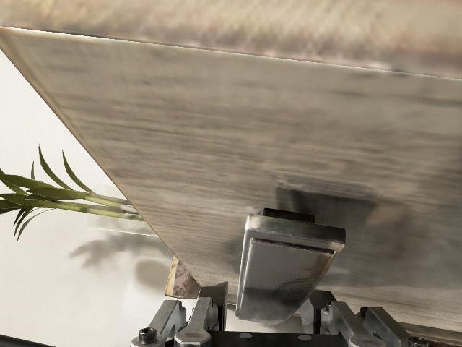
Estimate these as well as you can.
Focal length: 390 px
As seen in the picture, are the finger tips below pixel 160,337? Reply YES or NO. NO
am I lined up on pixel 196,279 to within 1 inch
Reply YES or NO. NO
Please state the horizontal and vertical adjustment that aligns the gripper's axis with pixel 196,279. left by 1.8 inches, down by 0.6 inches
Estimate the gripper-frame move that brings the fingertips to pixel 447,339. right by 6.6 inches, down by 3.2 inches, forward by 4.6 inches
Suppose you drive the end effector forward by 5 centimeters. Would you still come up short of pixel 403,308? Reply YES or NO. NO
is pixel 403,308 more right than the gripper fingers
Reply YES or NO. YES
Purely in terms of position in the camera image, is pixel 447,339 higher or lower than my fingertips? lower
